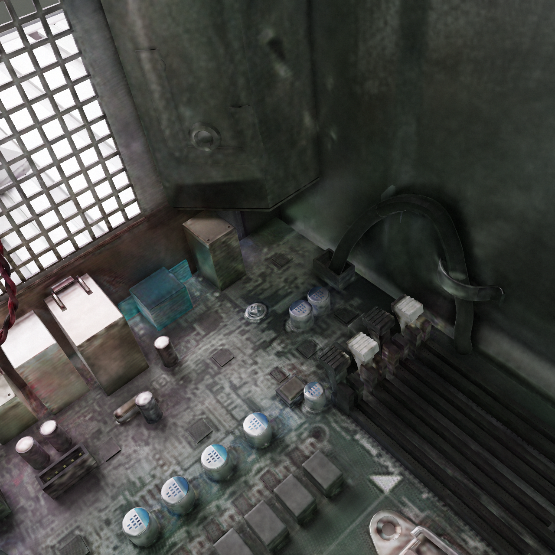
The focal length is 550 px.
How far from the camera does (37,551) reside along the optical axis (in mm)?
152

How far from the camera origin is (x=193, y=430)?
0.170m

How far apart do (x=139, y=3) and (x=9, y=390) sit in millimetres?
118

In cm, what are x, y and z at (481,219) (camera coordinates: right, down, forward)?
(5.6, -1.6, 15.1)

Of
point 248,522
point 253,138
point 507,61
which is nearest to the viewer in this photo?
point 507,61

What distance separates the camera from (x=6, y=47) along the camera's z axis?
0.440 m

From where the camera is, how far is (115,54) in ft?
0.497

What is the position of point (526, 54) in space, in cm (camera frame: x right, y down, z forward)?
(5.2, -4.6, 11.5)

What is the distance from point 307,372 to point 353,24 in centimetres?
10.4

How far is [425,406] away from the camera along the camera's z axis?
167 mm

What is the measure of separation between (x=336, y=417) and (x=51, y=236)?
0.603 feet

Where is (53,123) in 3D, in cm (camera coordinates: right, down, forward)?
(-14.3, -9.8, 35.2)

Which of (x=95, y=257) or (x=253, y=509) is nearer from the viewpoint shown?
(x=253, y=509)

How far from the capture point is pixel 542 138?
123mm

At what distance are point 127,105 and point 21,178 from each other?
0.037 metres

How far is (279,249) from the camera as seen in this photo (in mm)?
219

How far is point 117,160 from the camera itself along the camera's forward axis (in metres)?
0.338

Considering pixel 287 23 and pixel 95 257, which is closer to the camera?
pixel 287 23

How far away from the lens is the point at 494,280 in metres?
0.161

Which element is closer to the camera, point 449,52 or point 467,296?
point 449,52

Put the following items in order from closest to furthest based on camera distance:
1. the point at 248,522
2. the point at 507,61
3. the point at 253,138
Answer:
the point at 507,61 → the point at 248,522 → the point at 253,138

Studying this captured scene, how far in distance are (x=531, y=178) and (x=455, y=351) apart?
0.220 ft

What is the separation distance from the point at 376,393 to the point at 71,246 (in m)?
0.174
